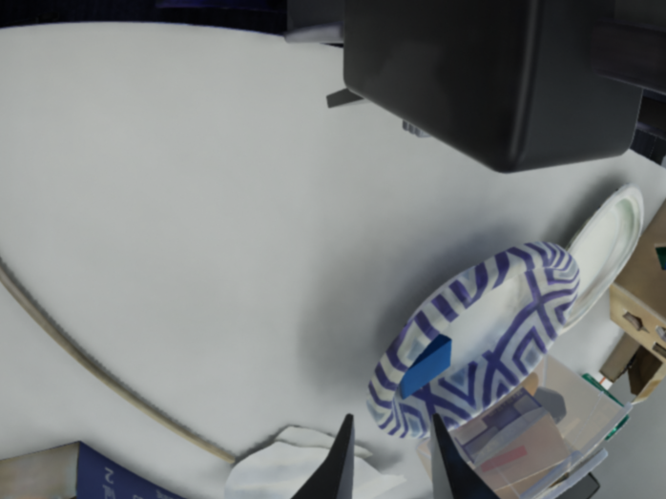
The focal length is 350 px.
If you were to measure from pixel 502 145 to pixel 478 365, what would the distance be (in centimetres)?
25.0

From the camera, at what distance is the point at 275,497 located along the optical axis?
236mm

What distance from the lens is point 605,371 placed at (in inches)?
20.02

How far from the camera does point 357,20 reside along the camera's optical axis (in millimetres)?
35

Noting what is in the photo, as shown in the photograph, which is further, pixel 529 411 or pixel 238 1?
pixel 238 1

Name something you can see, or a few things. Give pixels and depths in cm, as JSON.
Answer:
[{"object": "thin wooden stick", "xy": [66, 345], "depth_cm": 12.3}, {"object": "wooden shape sorter box", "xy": [655, 308], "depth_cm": 23.8}]

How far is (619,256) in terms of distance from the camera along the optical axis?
0.253 meters

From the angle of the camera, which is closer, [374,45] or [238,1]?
[374,45]

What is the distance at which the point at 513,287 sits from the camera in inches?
8.14

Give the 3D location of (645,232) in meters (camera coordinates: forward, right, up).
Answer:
(0.277, 0.346, 0.009)

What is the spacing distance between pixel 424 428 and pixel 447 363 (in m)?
0.047

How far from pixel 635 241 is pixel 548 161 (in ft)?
1.130

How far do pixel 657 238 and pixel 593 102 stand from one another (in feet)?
1.357

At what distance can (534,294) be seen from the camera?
0.663 ft

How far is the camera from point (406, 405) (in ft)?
0.658

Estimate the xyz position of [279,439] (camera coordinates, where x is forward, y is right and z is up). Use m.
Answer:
(0.210, -0.040, -0.127)

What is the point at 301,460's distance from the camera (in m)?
0.232

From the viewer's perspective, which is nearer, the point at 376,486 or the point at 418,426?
the point at 418,426
